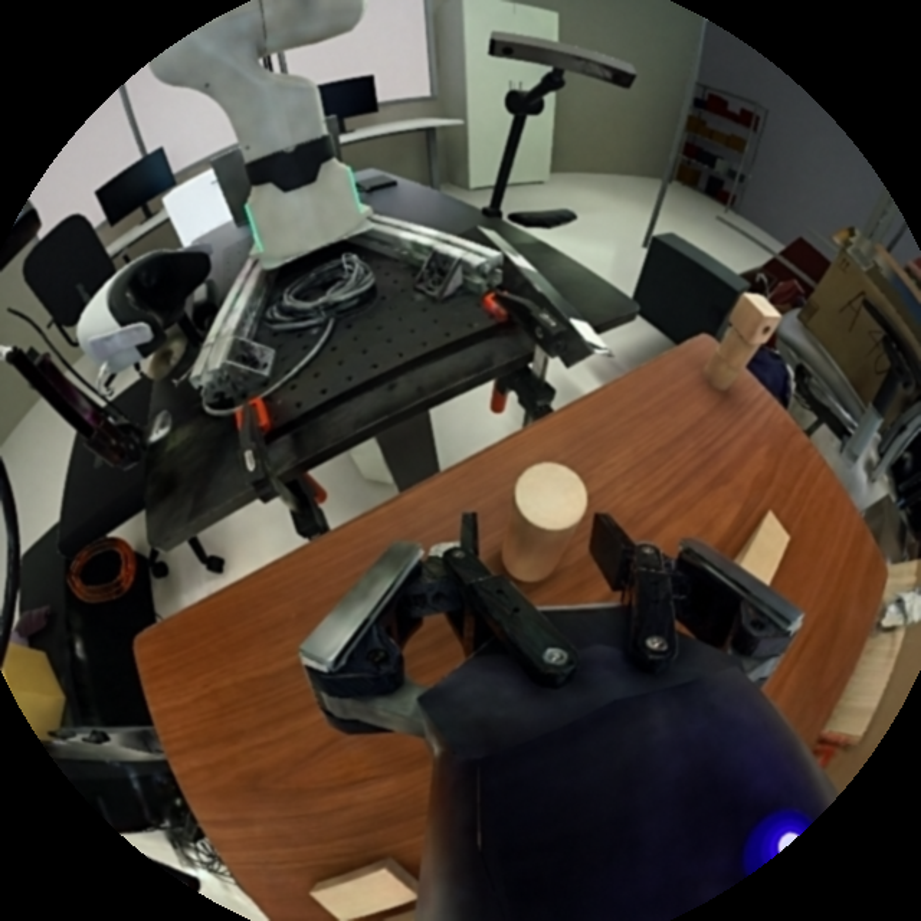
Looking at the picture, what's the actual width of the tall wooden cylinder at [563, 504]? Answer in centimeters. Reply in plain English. A gripper closing on the tall wooden cylinder at [563, 504] needs an opening of about 2.9 cm.
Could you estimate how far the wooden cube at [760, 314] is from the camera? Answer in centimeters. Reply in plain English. The camera is separated from the wooden cube at [760, 314] by 17.1 cm.
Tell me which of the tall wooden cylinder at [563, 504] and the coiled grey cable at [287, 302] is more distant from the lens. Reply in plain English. Looking at the tall wooden cylinder at [563, 504] and the coiled grey cable at [287, 302], the one further back is the coiled grey cable.
